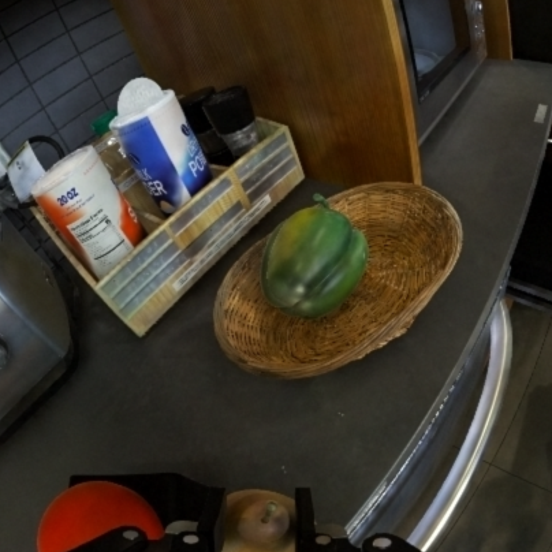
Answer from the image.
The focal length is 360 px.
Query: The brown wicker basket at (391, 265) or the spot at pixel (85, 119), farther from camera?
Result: spot at pixel (85, 119)
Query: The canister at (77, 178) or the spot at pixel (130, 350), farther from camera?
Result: spot at pixel (130, 350)
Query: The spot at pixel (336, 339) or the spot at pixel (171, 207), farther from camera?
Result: spot at pixel (171, 207)
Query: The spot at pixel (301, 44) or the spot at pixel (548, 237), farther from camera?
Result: spot at pixel (548, 237)
